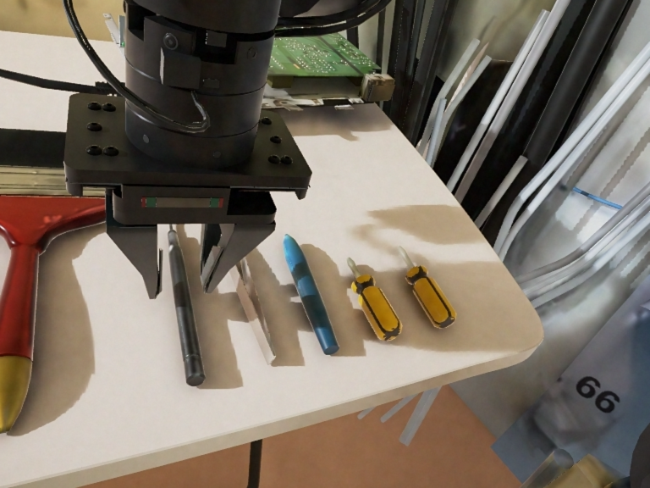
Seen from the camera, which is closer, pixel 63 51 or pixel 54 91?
pixel 54 91

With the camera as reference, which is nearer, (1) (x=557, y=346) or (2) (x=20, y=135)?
(2) (x=20, y=135)

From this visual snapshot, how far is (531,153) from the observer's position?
2.355 feet

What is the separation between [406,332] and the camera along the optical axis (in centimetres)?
30.9

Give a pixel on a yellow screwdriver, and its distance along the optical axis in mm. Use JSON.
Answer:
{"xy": [374, 313], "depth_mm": 298}

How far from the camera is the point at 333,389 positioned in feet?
0.867

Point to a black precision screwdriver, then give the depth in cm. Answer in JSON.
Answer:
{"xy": [174, 251], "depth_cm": 30.2}

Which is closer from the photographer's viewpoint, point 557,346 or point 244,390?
point 244,390

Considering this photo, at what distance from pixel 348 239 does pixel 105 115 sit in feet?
0.670

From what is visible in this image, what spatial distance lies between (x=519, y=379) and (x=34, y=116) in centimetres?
86.9

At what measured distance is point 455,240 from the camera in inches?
15.75

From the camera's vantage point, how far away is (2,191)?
11.78 inches

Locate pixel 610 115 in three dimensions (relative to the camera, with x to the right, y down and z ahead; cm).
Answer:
(34.7, -15.6, 56.7)

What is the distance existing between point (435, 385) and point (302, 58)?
35.7cm

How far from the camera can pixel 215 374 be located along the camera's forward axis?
255mm

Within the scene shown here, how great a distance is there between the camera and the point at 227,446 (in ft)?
0.792

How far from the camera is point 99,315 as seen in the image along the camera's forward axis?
0.265 metres

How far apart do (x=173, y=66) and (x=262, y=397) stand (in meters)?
0.170

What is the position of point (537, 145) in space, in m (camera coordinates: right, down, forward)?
(0.322, -0.150, 0.709)
